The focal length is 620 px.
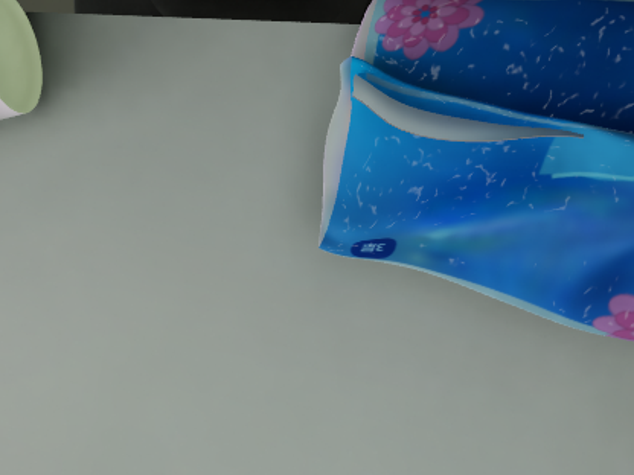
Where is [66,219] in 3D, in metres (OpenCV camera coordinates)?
(-0.120, -0.009, 0.279)

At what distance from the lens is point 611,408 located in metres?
0.25

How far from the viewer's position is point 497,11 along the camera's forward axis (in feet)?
0.67

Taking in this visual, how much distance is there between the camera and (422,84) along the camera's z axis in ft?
0.68

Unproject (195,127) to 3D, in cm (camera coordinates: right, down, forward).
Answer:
(-5.5, -4.9, 26.5)

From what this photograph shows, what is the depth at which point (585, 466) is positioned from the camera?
253mm

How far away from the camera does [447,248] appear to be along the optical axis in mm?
208

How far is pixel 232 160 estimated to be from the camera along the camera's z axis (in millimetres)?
264

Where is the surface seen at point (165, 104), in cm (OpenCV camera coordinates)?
(-6.9, -6.0, 26.6)

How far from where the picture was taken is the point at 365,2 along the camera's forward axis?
0.67 m

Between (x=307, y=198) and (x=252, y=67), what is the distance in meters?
0.06

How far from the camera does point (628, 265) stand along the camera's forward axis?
0.654 feet

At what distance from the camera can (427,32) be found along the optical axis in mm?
207
